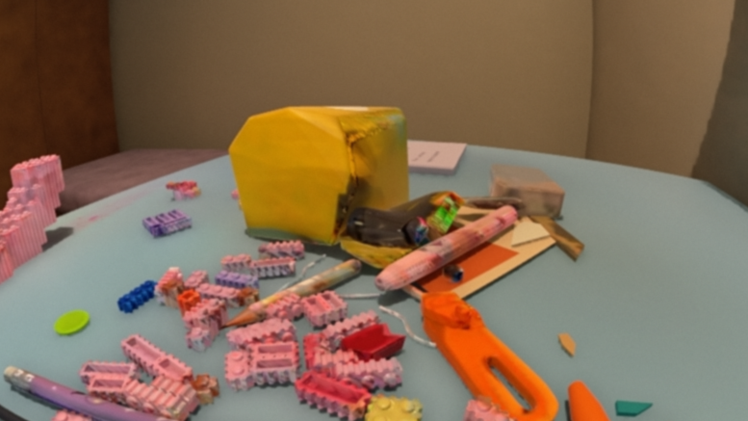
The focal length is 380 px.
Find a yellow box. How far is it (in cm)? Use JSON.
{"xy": [289, 197], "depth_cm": 21.1}
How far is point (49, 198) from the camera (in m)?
0.227
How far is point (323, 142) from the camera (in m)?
0.193
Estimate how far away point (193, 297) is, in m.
0.152
